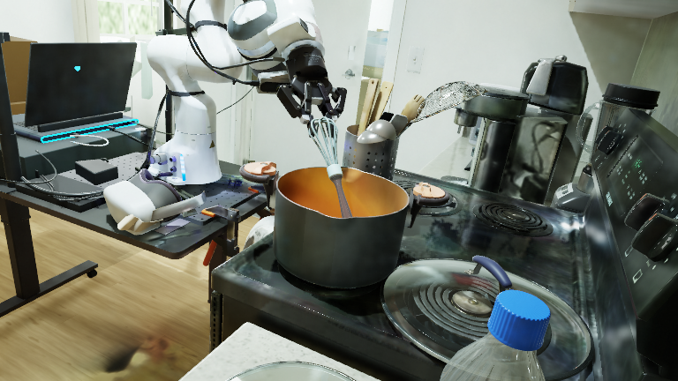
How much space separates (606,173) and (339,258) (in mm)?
588

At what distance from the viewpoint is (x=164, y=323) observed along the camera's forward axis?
1.924 metres

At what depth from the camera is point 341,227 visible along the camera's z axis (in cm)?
64.5

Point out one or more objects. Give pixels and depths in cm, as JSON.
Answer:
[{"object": "whisk", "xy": [334, 173], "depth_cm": 75.8}, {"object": "stove knob", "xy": [656, 234], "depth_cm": 47.6}, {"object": "laptop computer", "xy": [81, 79], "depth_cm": 139.0}]

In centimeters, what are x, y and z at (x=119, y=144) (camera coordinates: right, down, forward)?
(-74.3, -15.7, 149.9)

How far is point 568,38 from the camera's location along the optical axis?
1815 millimetres

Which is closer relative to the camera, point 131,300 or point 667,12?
point 667,12

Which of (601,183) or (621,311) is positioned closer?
(621,311)

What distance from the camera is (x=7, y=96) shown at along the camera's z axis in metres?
1.134

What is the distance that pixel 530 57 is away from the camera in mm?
1895

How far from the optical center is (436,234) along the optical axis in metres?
0.952

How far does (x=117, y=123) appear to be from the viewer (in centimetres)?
155.6

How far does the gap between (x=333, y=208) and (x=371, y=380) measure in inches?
14.13

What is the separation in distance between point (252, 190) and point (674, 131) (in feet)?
3.591

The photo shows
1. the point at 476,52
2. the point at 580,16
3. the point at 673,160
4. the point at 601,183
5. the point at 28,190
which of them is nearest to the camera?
the point at 673,160

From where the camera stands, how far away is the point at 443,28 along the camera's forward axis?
79.24 inches

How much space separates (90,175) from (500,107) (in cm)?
116.2

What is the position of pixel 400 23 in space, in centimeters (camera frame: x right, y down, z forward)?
(28.8, -78.5, 207.7)
